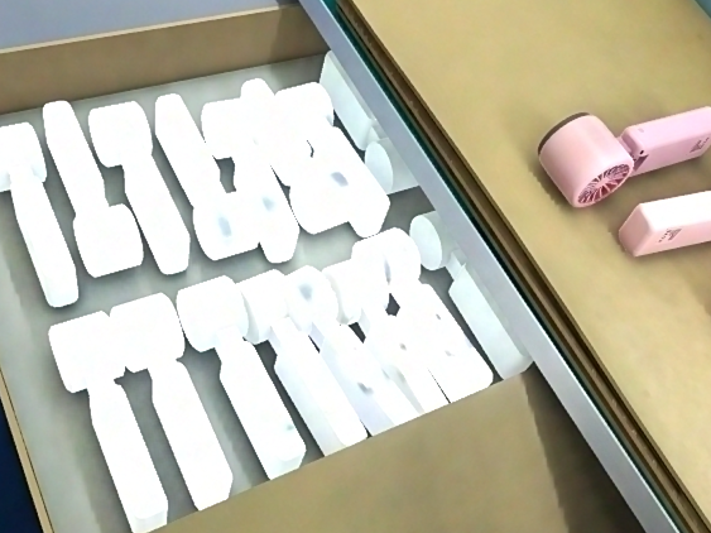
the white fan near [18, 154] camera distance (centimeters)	73
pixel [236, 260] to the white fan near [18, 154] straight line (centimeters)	21
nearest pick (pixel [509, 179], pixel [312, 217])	pixel [509, 179]
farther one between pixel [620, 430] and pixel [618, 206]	pixel [618, 206]
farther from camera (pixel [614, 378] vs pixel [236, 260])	pixel [236, 260]
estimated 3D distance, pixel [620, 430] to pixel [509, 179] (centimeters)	22
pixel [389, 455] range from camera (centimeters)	62
